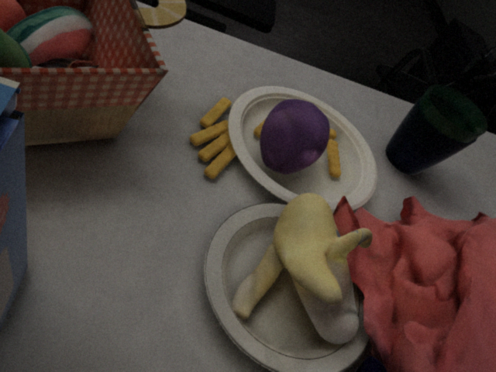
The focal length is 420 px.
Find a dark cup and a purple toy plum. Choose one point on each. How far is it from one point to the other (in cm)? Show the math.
Dark cup: at (461, 126), depth: about 51.1 cm
Purple toy plum: at (280, 139), depth: about 40.1 cm
Offset across the image: about 22.9 cm
Depth offset = 51.1 - 40.1 = 11.0 cm
Total distance = sqrt(offset across the image^2 + depth offset^2) = sqrt(22.9^2 + 11.0^2) = 25.4 cm
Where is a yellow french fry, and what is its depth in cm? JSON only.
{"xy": [208, 171], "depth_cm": 40.2}
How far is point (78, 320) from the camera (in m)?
0.292
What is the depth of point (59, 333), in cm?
28.3
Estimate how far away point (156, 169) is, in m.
0.391
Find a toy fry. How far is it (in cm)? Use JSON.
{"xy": [333, 170], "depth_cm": 46.7}
